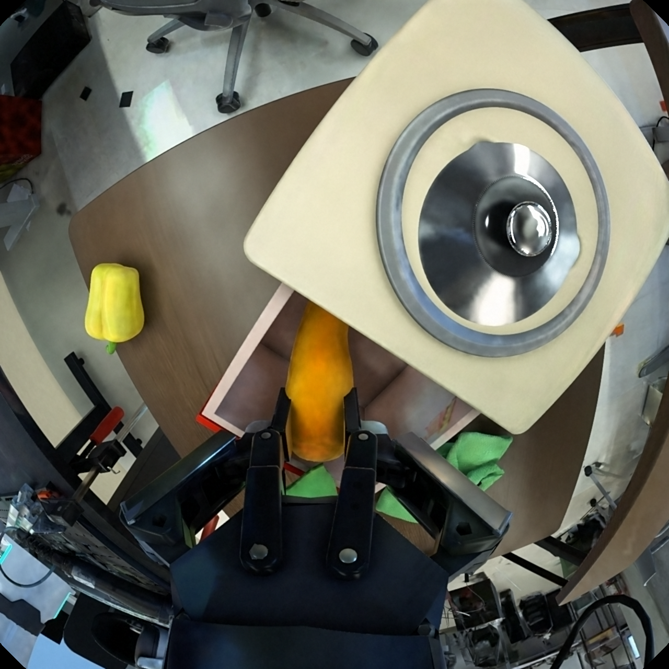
The camera's distance to the silver pot lid at <507, 273> comes out to 10cm.
Along the camera's viewing axis, the grey chair at <188, 15> is 31cm out.
The yellow bell pepper at <120, 308> has a depth from the camera of 19cm.
